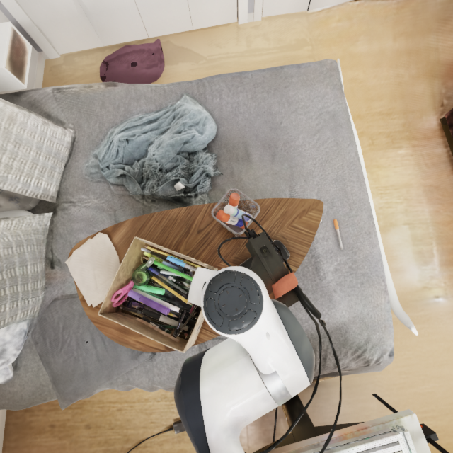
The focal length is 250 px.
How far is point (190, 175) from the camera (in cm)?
120.5
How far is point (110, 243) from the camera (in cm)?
73.2
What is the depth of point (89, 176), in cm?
128.1
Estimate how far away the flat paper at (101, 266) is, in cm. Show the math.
Actual span ~ 13.9 cm
Opposite edges: (75, 281), (118, 257)
Apparent span = sqrt((118 - 75)**2 + (281 - 257)**2) = 49 px
Distance from the camera = focal length * actual span / apparent span = 250 * 13.9 / 49 = 70.9 cm
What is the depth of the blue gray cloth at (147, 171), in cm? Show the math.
Actual span ~ 53.8 cm
Opposite edges: (111, 188), (208, 143)
Apparent span = sqrt((208 - 111)**2 + (188 - 143)**2) = 107 px
Distance from the camera = focal length * actual span / apparent span = 250 * 53.8 / 107 = 125.7 cm
